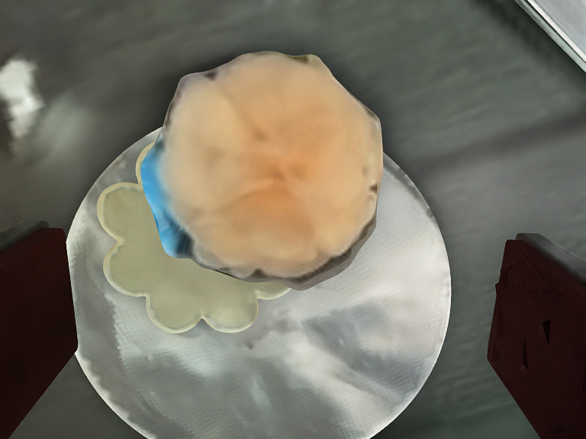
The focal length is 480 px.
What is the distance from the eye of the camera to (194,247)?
0.103m

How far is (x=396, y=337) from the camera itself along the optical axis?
12.1cm

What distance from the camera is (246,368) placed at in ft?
0.402

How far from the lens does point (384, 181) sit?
112 millimetres

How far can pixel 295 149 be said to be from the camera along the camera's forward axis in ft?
0.324

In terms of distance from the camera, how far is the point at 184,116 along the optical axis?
9.5 cm

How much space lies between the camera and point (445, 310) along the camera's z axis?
119mm

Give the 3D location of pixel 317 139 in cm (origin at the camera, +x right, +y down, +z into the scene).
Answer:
(0.5, -1.7, 10.0)

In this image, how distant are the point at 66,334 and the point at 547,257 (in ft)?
0.235

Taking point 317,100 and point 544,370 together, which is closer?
point 544,370

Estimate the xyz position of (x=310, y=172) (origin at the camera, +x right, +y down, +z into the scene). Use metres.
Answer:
(0.004, -0.010, 0.101)

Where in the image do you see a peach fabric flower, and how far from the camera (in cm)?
(281,159), 9.9 cm

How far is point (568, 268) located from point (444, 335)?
0.064 m

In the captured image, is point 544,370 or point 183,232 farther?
point 183,232

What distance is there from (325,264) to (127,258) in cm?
4.7

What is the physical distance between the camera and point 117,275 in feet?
0.377
